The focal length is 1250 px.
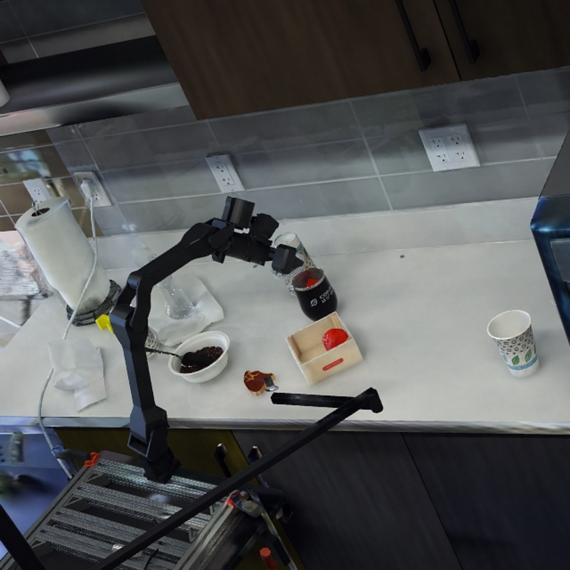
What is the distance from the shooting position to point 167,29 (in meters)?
2.47

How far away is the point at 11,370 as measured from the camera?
3312 mm

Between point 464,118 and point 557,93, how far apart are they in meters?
0.22

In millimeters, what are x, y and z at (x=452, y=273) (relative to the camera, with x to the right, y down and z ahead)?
(389, -26, 2890)

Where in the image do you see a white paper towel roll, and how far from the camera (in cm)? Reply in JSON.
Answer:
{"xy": [46, 233], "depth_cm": 319.6}

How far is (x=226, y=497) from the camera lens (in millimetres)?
2641

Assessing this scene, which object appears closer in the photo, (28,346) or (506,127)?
(506,127)

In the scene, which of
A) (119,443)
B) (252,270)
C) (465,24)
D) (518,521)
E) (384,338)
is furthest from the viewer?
(252,270)

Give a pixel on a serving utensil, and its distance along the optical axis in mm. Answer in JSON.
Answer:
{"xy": [194, 360], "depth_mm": 2951}

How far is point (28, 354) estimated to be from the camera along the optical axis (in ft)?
10.98

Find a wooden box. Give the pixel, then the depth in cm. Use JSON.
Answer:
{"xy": [311, 344], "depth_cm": 284.9}

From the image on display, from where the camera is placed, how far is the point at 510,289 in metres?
2.76

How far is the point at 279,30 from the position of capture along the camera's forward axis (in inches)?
93.16

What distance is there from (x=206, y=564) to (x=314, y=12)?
1.12 m

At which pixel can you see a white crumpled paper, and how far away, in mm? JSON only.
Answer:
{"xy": [85, 370], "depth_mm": 3117}

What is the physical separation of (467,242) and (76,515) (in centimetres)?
110.4

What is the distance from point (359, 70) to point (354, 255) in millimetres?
837

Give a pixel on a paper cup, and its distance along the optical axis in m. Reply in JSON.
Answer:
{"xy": [520, 343], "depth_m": 2.443}

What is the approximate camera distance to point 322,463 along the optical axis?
275.9 cm

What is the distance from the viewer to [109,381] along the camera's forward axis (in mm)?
3082

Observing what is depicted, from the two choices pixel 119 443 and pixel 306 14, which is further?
pixel 119 443

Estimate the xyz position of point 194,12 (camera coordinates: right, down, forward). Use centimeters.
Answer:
(-17.5, -52.9, 241.8)
